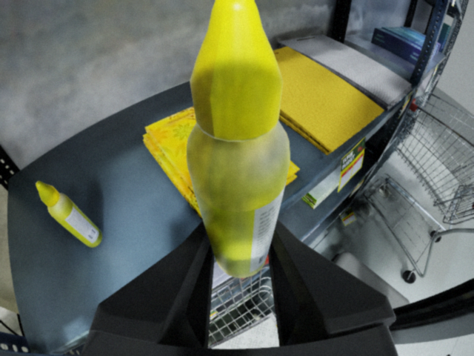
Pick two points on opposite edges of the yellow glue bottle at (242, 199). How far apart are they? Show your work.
Actual size ≈ 2.5 cm
Opposite edges: (197, 200), (282, 199)
Size in pixels = √((282 - 197)² + (200 - 199)²) = 85 px
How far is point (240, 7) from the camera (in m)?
0.031
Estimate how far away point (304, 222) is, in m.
0.699
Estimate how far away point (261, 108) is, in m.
0.042
